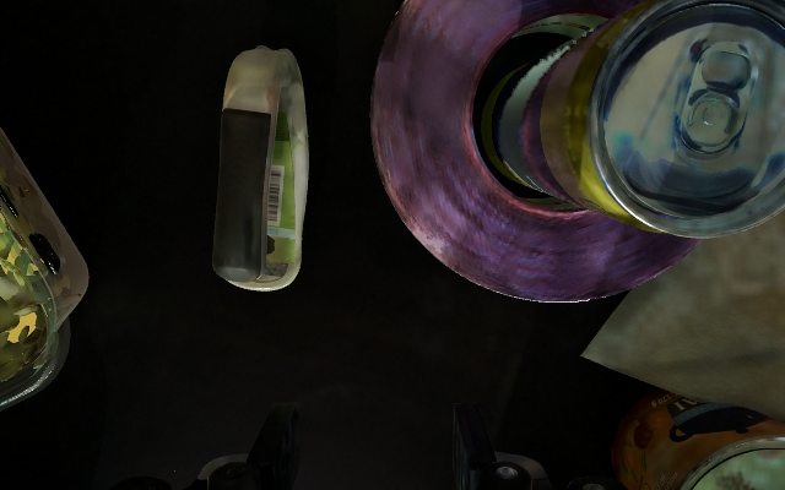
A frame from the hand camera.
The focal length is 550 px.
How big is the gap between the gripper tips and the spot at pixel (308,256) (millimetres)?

about 118 mm

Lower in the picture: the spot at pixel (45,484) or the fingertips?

the spot at pixel (45,484)

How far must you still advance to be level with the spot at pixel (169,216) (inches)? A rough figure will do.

about 4 in

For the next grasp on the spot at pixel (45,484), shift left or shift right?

left

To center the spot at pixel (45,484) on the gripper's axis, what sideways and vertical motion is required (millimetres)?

184 mm left, 91 mm down

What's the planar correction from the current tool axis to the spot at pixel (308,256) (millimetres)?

37 mm left, 36 mm up

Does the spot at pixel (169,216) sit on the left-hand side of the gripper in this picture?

yes

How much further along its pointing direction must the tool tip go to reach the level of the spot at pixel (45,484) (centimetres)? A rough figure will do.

about 11 cm

